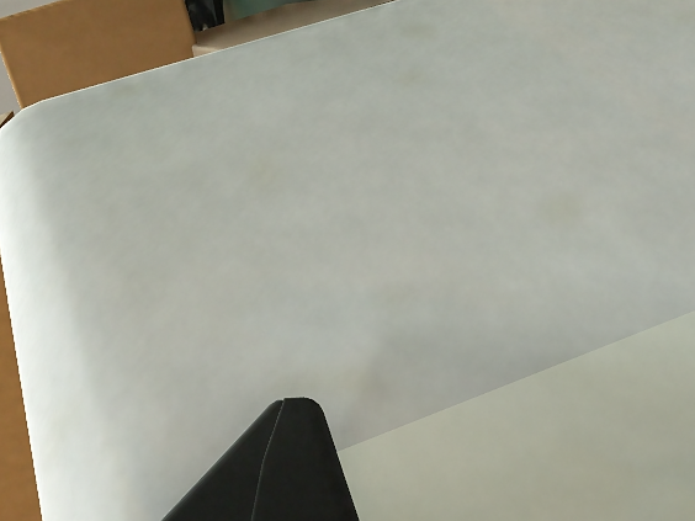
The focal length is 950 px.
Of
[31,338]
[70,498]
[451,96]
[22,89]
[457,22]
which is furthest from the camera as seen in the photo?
[22,89]

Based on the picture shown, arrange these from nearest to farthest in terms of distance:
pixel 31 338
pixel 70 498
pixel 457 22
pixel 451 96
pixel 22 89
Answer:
pixel 70 498, pixel 31 338, pixel 451 96, pixel 457 22, pixel 22 89

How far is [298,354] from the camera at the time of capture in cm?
12.3

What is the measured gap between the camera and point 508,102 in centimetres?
16.4

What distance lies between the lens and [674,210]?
135mm

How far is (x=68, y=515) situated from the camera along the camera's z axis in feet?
0.37

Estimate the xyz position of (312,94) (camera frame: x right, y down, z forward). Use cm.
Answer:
(-0.6, -3.1, 17.6)

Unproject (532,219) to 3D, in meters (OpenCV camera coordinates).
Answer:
(0.027, -0.006, 0.138)

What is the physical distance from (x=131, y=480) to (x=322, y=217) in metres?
0.05

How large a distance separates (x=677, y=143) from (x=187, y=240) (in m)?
0.08

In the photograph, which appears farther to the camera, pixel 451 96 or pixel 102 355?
pixel 451 96

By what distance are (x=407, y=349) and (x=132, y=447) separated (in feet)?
0.12

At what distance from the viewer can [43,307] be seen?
14.1 cm

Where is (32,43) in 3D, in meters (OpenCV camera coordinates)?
(-0.189, -0.130, 0.577)

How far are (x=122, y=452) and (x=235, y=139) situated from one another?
0.227ft

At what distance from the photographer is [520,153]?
0.497 feet

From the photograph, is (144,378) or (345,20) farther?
(345,20)

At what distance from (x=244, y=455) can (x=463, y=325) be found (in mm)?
54

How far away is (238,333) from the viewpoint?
0.13 meters

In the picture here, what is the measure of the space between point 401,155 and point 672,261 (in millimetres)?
49

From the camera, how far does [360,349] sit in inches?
4.80

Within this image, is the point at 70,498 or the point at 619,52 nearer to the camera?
the point at 70,498

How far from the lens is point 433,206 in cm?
14.4
